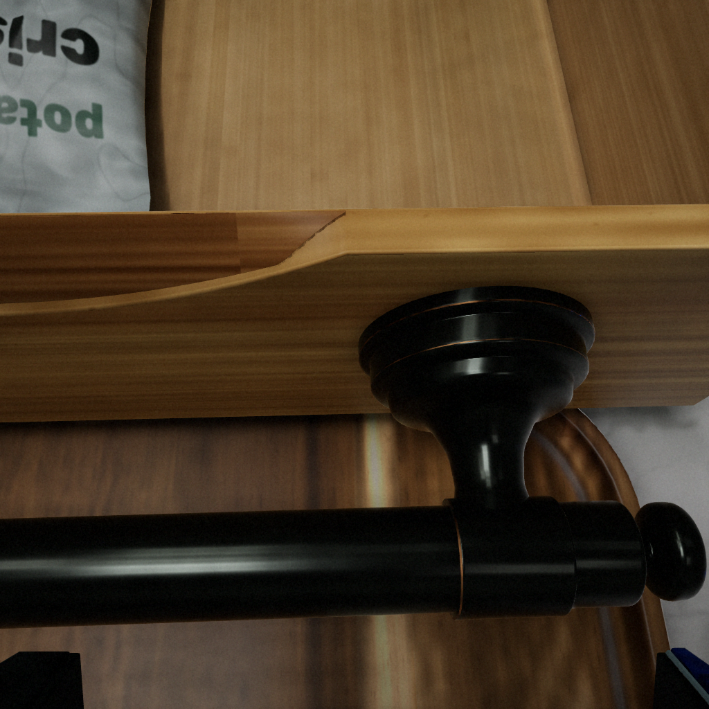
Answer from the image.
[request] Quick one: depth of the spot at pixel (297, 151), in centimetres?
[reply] 22.8 centimetres or so.
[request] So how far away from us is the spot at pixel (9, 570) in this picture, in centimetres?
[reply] It's about 11.4 centimetres away.
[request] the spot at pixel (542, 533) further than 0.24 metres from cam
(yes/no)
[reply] No.
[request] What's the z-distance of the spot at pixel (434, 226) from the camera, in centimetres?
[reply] 11.2 centimetres from the camera.
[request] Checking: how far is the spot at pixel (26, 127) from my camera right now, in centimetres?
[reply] It's 20.2 centimetres away.
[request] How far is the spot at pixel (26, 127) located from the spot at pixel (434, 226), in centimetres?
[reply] ~16.0 centimetres
